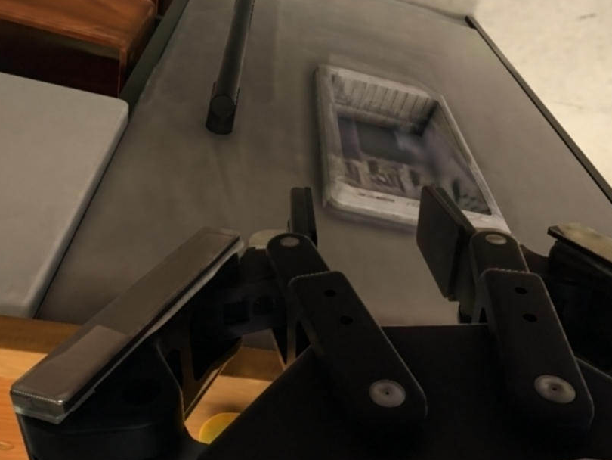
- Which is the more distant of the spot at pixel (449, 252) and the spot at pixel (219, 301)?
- The spot at pixel (449, 252).
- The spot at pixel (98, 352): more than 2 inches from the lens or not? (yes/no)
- Yes.
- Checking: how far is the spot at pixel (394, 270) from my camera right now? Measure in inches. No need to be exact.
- 9 inches.
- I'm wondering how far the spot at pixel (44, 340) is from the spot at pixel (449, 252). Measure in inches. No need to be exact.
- 5 inches.
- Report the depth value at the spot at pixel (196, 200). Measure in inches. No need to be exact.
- 9 inches.
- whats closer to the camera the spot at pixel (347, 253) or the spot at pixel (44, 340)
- The spot at pixel (44, 340).
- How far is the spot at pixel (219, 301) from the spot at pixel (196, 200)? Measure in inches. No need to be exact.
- 5 inches.
